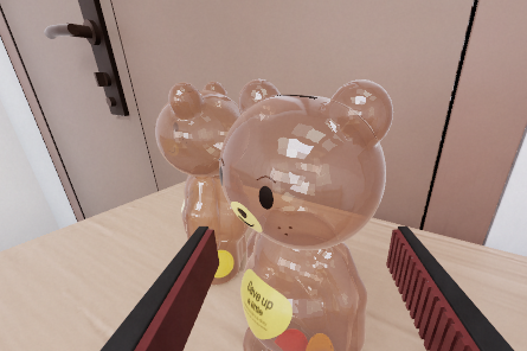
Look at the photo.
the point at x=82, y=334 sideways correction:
left 16.9 cm
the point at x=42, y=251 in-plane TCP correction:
left 29.5 cm; down 10.5 cm
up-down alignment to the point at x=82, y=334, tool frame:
down 10.6 cm
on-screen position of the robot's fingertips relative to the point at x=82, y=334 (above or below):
above
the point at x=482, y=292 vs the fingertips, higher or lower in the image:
lower
